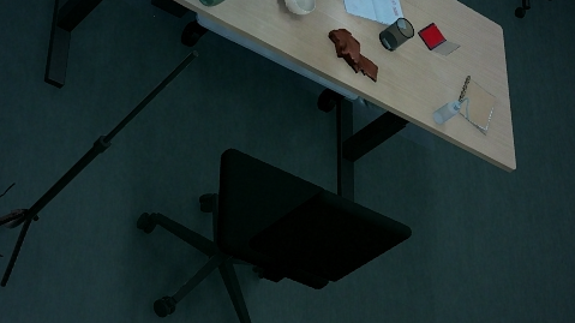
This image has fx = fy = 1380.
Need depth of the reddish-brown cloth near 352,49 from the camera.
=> 483 centimetres.
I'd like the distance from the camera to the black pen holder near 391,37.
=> 499 centimetres.
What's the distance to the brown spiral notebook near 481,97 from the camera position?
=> 526 centimetres.
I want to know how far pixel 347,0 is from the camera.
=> 501 centimetres.
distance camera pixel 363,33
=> 499 centimetres.
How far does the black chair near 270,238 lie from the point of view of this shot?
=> 435 centimetres.
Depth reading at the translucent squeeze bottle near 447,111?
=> 497 centimetres.
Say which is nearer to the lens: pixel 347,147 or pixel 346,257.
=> Pixel 346,257.
